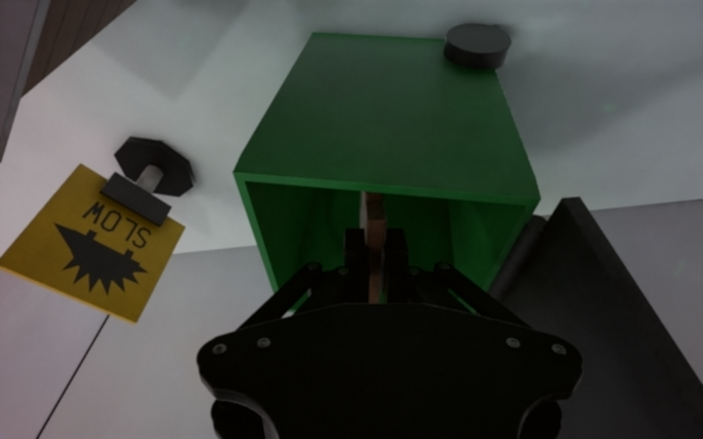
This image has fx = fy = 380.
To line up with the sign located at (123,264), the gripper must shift left.
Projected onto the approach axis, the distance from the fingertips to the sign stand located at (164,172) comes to 6 inches.
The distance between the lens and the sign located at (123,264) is 10 inches.
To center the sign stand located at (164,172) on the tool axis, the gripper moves 6 inches to the left and 1 inch down.
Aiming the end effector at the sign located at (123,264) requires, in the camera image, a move down.
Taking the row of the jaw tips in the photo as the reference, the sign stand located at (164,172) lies above it.
